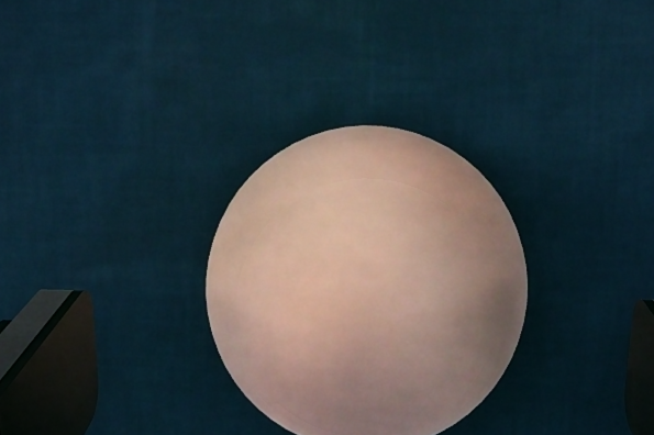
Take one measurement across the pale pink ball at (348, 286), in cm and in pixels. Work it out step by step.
Real span ~ 5.7 cm
Endpoints: (206, 286), (527, 286)
Span in the image = 527 - 206 = 321 px
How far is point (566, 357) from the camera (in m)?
0.21
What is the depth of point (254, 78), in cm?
20.4
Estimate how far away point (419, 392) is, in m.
0.15
